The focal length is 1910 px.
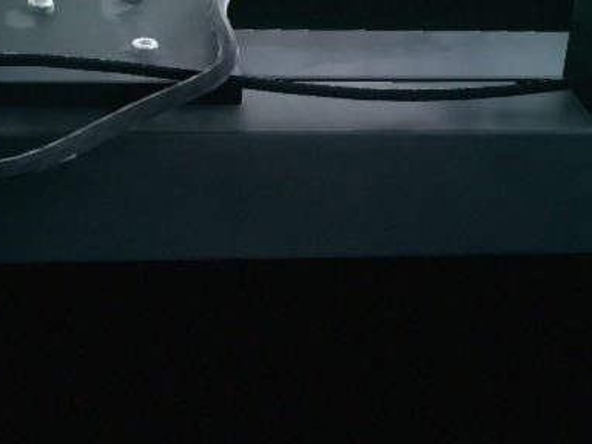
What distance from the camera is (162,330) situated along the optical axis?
0.60 metres

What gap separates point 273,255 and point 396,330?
5.2cm

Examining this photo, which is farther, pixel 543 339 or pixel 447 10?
pixel 447 10

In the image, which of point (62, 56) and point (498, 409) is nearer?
point (62, 56)

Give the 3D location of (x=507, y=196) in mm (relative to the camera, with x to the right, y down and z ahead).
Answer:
(67, -8, 601)

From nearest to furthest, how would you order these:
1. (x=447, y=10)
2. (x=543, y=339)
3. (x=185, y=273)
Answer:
1. (x=185, y=273)
2. (x=543, y=339)
3. (x=447, y=10)

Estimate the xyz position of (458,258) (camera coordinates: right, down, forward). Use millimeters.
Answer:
(52, 12, 609)

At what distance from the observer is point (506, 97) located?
0.61 m

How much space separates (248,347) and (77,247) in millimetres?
68

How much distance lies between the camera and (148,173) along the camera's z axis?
573 mm

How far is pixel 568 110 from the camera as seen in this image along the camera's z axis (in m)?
0.61

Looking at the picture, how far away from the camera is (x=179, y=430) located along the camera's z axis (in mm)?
620

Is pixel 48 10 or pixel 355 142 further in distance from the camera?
pixel 48 10

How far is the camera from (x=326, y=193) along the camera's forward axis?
58.8 cm

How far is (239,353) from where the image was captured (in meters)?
0.61

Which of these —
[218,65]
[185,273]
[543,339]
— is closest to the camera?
[218,65]

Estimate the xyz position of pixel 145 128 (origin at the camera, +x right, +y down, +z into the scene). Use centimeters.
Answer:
(-4.5, -2.8, 57.0)

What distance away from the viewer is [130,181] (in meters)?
0.57

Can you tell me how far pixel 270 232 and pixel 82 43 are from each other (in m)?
0.09

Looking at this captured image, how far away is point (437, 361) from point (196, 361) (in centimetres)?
8.0

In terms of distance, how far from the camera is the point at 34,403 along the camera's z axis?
0.60 metres

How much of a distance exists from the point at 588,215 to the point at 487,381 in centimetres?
6.7

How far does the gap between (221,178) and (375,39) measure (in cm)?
9.9
